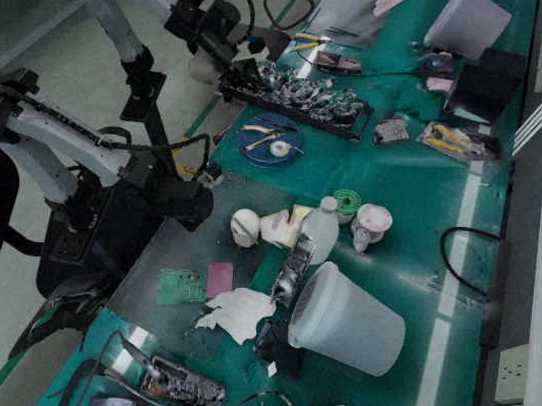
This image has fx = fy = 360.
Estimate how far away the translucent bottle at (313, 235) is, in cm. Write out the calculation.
Real size ≈ 7.7 cm
Opposite edges: (297, 229), (334, 243)
Size in pixels = √((334 − 297)² + (243 − 229)²) = 40 px
Distance from the camera = focal length × real size / size in pixels = 360 × 7.7 / 40 = 69.3 cm
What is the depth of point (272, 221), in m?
0.874
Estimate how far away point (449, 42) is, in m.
1.108
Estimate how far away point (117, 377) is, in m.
0.700
